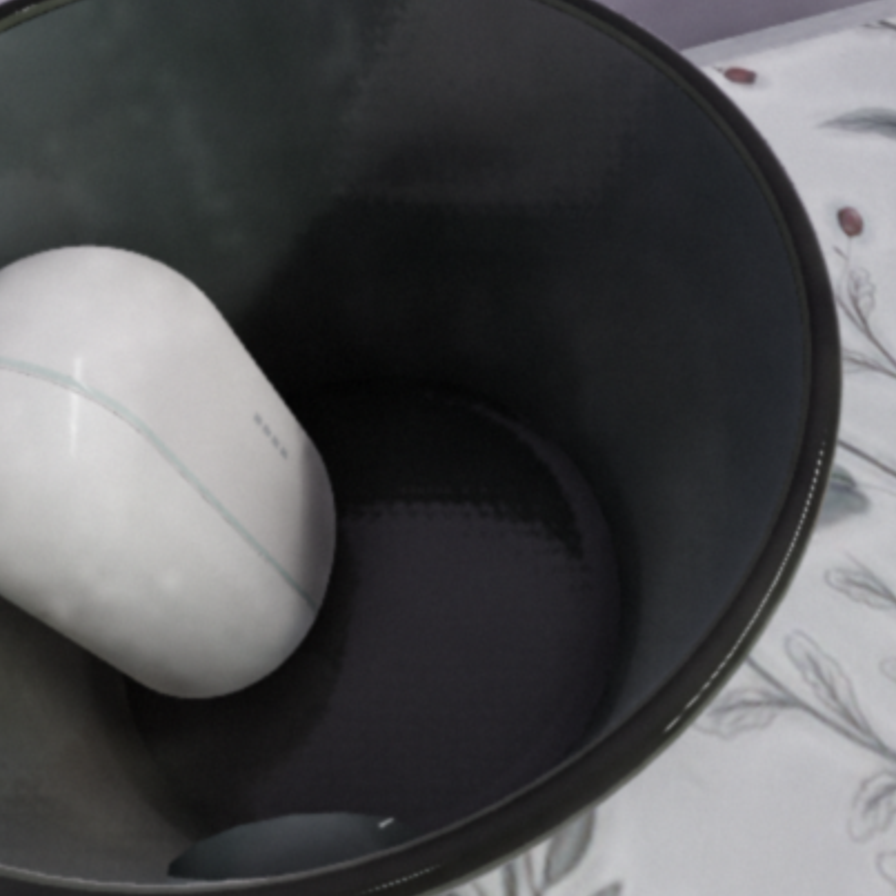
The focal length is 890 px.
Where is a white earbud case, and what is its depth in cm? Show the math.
Position in the image: (96, 501)
Edges: (37, 617), (224, 320)
Size in pixels = √((224 - 37)² + (617 - 320)²) = 351 px
Real size ≈ 3.6 cm
Distance from the camera = focal length × real size / size in pixels = 890 × 3.6 / 351 = 9.1 cm
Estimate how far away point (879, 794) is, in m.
0.133
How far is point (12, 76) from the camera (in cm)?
9.0
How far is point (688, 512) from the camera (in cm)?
10.6
